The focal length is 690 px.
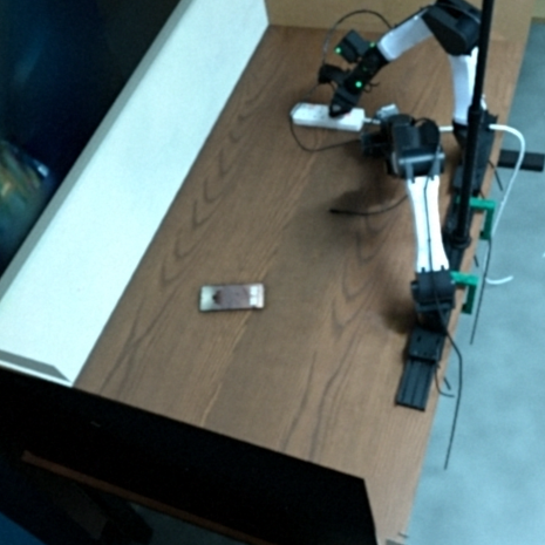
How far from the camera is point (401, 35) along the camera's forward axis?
5.484ft

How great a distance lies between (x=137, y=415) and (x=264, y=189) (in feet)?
3.693

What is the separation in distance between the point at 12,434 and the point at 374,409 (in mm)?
768

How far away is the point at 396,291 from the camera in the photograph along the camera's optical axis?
5.518ft

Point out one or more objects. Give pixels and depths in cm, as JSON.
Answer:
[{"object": "phone", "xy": [210, 298], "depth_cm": 172.7}]

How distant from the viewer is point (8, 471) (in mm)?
2328

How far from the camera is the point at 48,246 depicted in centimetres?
145.8

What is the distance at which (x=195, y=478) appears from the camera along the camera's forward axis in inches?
43.39

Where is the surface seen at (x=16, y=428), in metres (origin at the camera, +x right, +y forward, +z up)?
(-0.502, 1.329, -0.306)

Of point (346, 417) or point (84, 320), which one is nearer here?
point (346, 417)

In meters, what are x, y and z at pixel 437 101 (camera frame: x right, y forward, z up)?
(0.474, 2.054, 0.493)

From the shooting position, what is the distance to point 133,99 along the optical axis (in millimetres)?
1684

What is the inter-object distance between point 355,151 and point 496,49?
1.888ft

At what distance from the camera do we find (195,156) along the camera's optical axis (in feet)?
6.723

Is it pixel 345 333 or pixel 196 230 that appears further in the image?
pixel 196 230

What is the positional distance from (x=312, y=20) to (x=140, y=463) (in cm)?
167.9

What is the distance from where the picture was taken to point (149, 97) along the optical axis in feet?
5.730

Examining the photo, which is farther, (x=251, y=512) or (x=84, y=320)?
(x=84, y=320)
